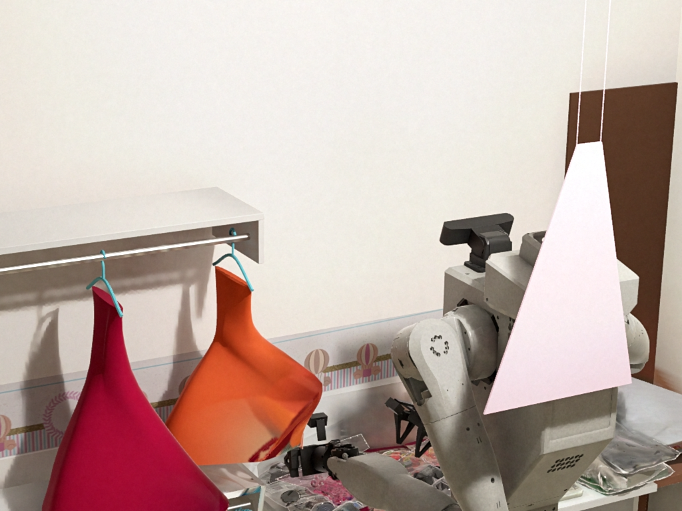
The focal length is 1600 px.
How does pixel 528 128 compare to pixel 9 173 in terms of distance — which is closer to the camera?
pixel 9 173

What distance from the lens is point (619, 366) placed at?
313.3 centimetres

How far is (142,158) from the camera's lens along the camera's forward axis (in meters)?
3.559

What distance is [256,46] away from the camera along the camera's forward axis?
11.882 feet

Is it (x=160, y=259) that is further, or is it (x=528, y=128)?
(x=528, y=128)

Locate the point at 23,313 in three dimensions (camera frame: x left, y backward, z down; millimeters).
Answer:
(699, -3522, 128)

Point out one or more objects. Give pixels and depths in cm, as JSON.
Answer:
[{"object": "grey plastic bag", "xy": [621, 458], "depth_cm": 388.6}]

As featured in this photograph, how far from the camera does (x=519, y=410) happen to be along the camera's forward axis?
3207mm

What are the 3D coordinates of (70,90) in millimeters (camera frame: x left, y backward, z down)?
(581, -3433, -355)

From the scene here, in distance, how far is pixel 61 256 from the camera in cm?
352.9

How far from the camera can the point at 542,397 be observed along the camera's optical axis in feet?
10.028

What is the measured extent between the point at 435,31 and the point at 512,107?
1.029 feet

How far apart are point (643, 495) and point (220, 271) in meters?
1.300

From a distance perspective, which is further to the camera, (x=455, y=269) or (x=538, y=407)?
(x=455, y=269)

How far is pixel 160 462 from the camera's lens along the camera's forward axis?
3400mm

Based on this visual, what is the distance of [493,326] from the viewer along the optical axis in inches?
128.11

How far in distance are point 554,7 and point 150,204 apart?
46.55 inches

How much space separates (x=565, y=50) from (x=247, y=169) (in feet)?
3.013
